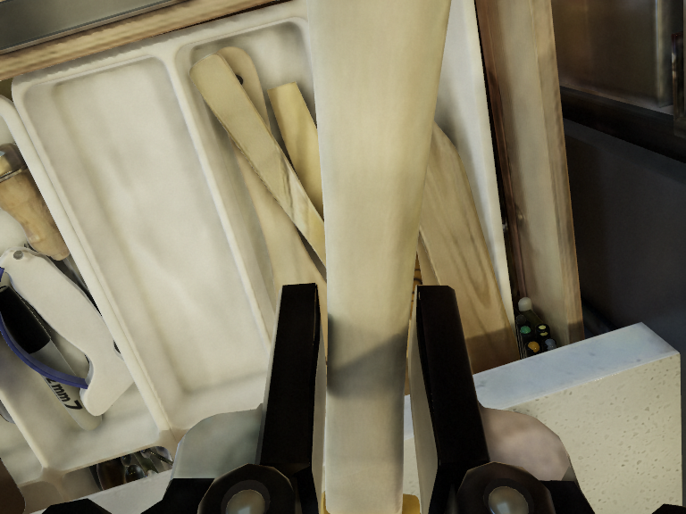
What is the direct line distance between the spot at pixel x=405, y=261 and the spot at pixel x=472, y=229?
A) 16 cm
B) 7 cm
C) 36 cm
C

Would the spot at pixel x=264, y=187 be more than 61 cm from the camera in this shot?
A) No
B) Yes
A

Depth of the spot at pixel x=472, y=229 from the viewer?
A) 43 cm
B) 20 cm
A

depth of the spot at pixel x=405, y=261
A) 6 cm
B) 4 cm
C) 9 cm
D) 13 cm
C

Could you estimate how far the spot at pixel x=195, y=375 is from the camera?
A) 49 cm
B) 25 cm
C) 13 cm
A

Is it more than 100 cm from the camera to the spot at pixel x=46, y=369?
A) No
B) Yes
A

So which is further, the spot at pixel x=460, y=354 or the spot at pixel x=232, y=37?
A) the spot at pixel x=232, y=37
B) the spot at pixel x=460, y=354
A

